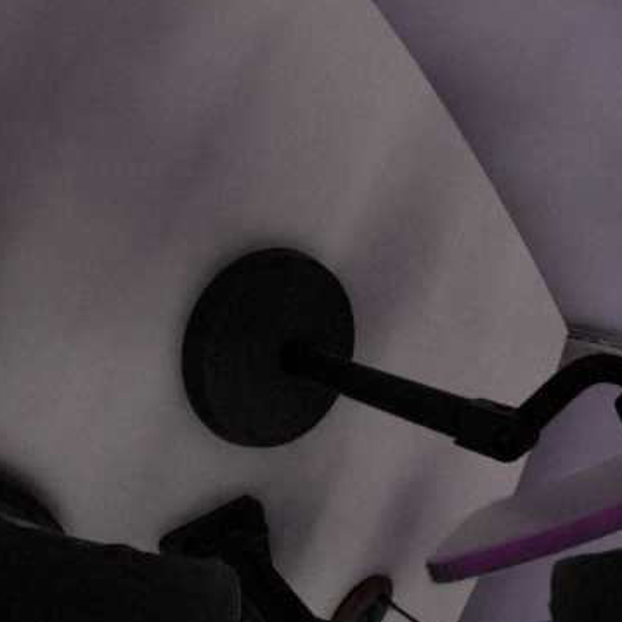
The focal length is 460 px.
**Tell me the distance from the camera to the point at (345, 189). (in millimeters)**
281 mm

**Compute the norm of the vector from the black phone stand at (238, 352) to the point at (191, 416). (in millimeters)**
45 mm

**How far off is the black phone stand at (238, 352) from whoever took this picture (millimeters)?**
225 mm

**Distance from the point at (465, 285) to the point at (368, 2) (millimeters)?**
258 mm

**Is it the case that the point at (368, 2) is closer to the camera than the point at (465, 285)? Return a boolean.**
true

**How much depth separates the point at (574, 156) from the point at (551, 333) (millimeters)?**
270 mm

